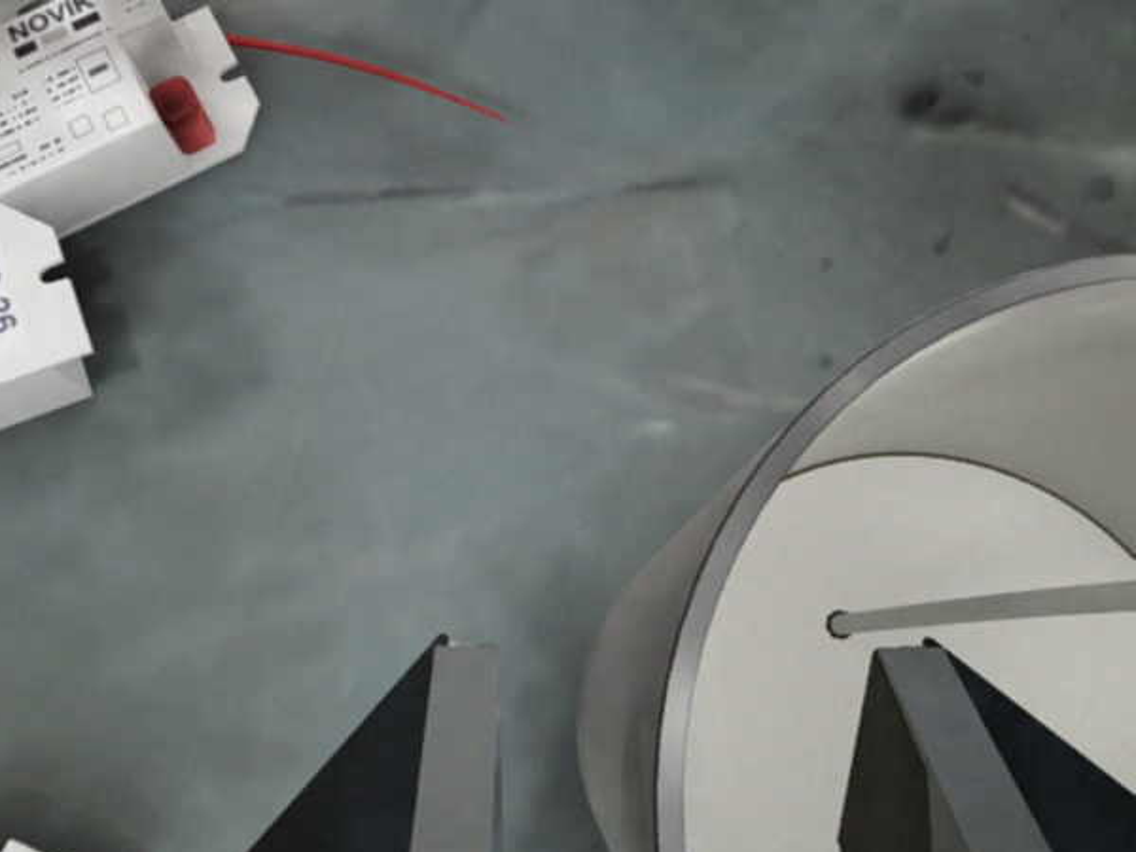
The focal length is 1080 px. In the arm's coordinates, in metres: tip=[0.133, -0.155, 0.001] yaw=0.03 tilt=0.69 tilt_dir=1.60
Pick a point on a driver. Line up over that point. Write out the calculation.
Driver: pixel (82, 105)
Where the gripper would land: (622, 723)
Offset right in the picture ≈ -0.122 m
Offset up in the picture ≈ 0.141 m
Picture right, in the arm's axes = (cos(yaw), sin(yaw)) = (cos(0.03), sin(0.03)) = (1.000, 0.030)
Picture up, in the arm's axes = (-sin(yaw), cos(yaw)) = (-0.030, 1.000)
Move = offset right · picture right + offset up · picture up = -0.122 · (1.000, 0.030) + 0.141 · (-0.030, 1.000) = (-0.126, 0.137) m
Goal = tip + move = (0.133, -0.155) + (-0.126, 0.137) = (0.007, -0.018) m
Length of the move = √((-0.126)² + 0.137²) = 0.186 m
Lined up before moving (within 0.02 m)? 0.186 ≥ 0.02, so no
